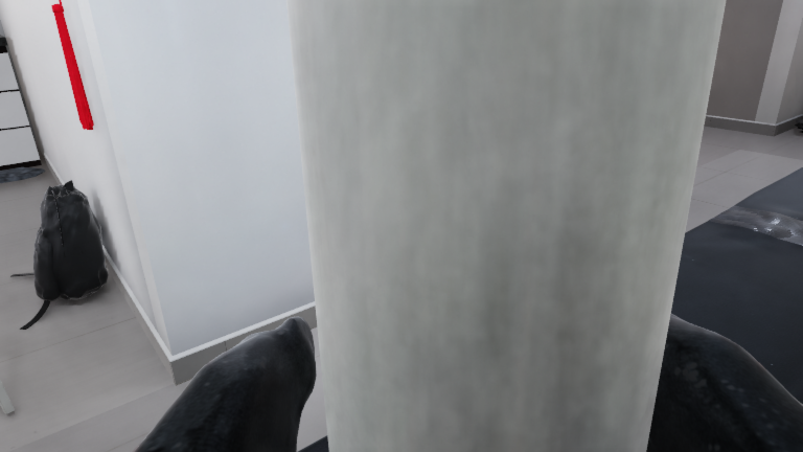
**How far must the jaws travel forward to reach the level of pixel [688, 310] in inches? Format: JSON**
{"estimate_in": 10.2}

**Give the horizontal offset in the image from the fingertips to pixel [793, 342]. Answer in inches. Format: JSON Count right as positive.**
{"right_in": 10.2}

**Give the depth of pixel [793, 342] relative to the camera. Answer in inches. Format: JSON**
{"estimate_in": 14.2}

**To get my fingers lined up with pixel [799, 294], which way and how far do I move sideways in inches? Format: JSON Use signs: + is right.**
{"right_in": 12.0}

